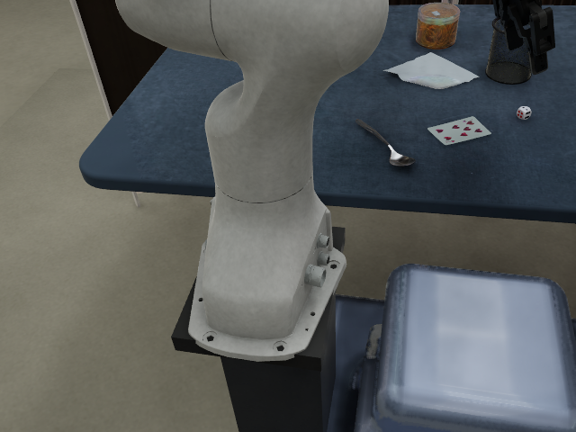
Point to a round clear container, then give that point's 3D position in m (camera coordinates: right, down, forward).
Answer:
(423, 38), at (0.273, -0.359, 1.146)

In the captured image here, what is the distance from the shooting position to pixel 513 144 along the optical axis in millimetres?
901

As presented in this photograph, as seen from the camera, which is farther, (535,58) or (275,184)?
(535,58)

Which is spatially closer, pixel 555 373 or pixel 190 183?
pixel 555 373

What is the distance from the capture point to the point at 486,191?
82.3cm

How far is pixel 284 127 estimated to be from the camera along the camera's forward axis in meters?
0.530

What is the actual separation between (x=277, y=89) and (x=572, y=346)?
411 mm

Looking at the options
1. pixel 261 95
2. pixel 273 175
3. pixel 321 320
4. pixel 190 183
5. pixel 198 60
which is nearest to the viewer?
pixel 261 95

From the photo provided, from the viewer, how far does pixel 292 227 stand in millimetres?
612

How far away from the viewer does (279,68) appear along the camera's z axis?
468 millimetres

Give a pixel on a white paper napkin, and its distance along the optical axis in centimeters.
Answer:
(427,67), 108.9 centimeters

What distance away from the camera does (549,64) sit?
1.078 meters

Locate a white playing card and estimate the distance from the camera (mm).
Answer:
[445,136], 924 mm

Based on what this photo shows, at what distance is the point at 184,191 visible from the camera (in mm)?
892

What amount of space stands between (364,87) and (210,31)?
2.048 ft

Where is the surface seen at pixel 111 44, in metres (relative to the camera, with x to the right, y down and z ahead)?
(-0.504, -0.488, 1.617)

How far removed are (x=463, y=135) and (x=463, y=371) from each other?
0.463m

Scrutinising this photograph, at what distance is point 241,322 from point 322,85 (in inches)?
10.59

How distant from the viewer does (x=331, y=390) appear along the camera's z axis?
95.6 cm

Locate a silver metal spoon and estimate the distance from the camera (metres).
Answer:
(396, 157), 0.889 metres

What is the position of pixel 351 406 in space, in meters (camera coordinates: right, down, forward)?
(0.108, 0.323, 0.964)
